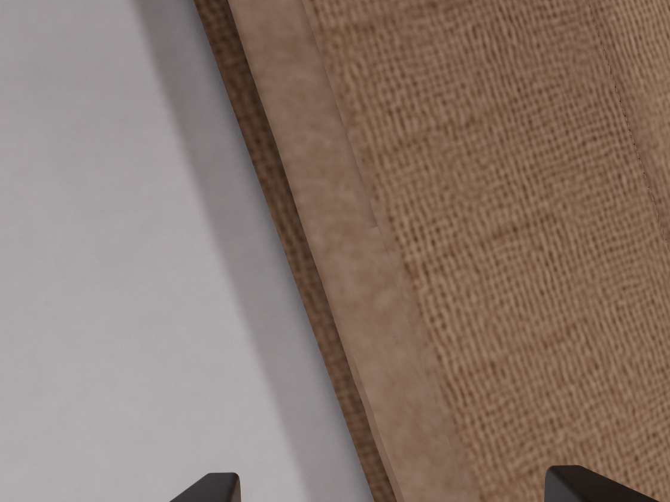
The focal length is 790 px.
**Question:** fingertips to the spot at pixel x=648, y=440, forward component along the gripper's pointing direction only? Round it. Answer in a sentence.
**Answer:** For the fingertips to be even with the spot at pixel x=648, y=440, the arm must advance 10 cm.

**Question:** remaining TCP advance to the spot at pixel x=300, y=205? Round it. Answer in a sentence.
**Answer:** To be level with the spot at pixel x=300, y=205, the gripper must still advance 8 cm.

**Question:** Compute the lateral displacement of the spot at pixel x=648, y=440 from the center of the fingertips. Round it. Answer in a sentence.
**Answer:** The arm's lateral step to align the jaws with the spot at pixel x=648, y=440 is 8 cm to the right.

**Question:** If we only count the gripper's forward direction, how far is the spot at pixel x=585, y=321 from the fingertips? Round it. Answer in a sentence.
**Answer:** The remaining forward travel before the fingers are even with the spot at pixel x=585, y=321 is 10 cm.

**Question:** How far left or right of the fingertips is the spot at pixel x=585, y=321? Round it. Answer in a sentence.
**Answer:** The horizontal offset in the image from the tool tip to the spot at pixel x=585, y=321 is 6 cm to the right.

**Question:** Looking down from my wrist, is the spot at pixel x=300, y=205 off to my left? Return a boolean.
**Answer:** True

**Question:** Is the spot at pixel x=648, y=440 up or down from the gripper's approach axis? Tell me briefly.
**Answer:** It's down in the gripper's frame.

